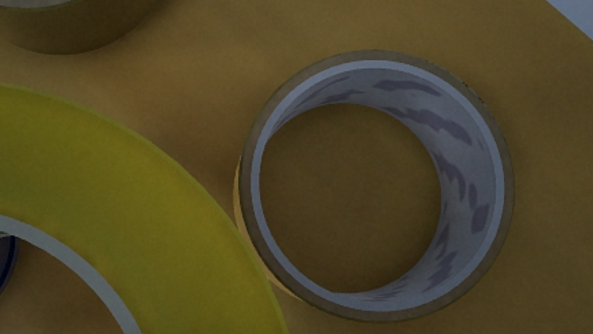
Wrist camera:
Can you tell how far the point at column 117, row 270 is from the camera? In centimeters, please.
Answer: 9.7 centimeters
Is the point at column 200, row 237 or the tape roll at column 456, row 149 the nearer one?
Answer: the point at column 200, row 237
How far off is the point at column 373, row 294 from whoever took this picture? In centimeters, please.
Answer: 21.9 centimeters
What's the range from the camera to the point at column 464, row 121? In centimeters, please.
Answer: 20.8 centimeters
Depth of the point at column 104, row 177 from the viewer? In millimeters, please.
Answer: 99 millimeters
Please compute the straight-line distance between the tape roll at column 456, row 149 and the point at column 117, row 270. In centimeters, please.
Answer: 15.6 centimeters
